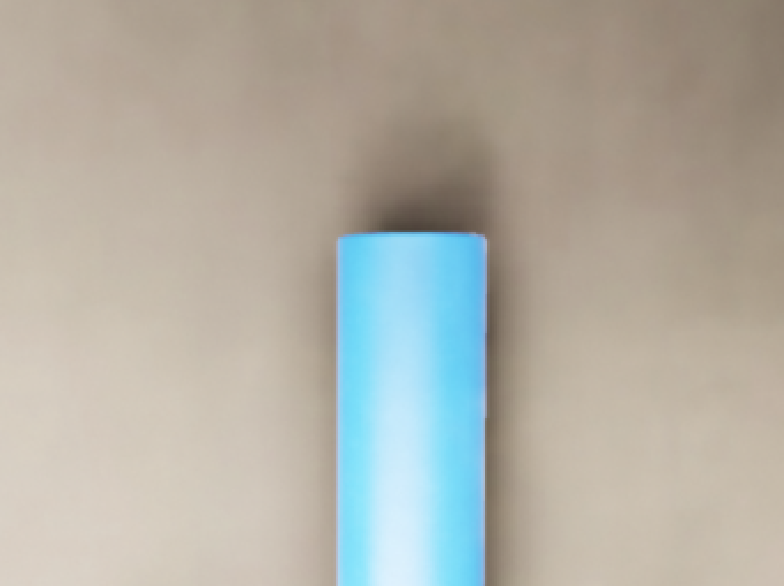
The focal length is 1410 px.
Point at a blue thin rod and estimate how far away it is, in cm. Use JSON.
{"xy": [412, 302], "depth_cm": 13.4}
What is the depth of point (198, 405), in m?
0.150
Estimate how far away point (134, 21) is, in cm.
14.7
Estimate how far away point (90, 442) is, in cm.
15.0
